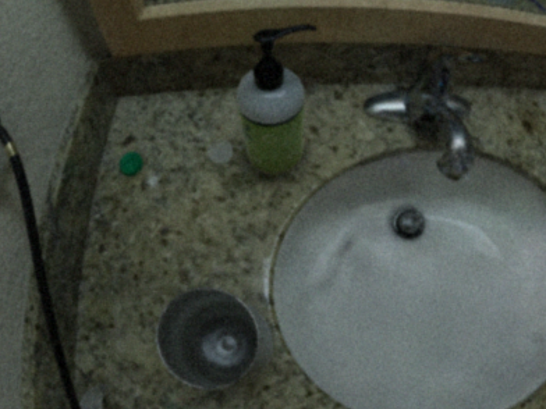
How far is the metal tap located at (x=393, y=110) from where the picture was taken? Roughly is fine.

18 inches.

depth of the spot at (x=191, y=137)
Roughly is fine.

It's roughly 18 inches from the lens.

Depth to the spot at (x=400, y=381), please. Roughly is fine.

I'd estimate 16 inches.

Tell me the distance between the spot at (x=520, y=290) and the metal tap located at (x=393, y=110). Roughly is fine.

Estimated: 13 inches.

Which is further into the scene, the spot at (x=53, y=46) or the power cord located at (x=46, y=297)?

Farther: the spot at (x=53, y=46)

